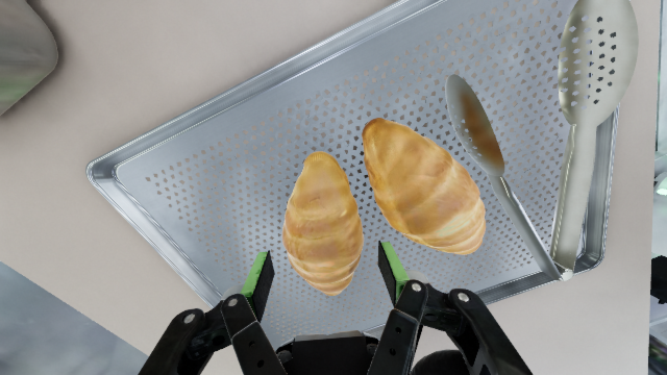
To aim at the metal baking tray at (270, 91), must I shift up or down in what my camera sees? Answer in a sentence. Camera frame says up.
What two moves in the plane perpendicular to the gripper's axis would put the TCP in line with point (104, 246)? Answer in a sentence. Move 218mm left and 19mm down.
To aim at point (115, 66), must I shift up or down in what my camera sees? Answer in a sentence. Camera frame says up.
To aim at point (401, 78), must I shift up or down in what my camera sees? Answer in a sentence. Camera frame says up.
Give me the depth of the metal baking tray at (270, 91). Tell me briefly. About 149mm from the camera.
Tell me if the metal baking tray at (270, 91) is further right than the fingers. no
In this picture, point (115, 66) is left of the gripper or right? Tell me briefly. Going by the photo, left.
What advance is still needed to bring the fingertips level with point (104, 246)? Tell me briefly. 37mm or so.
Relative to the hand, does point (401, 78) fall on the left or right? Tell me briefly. Right, no doubt.
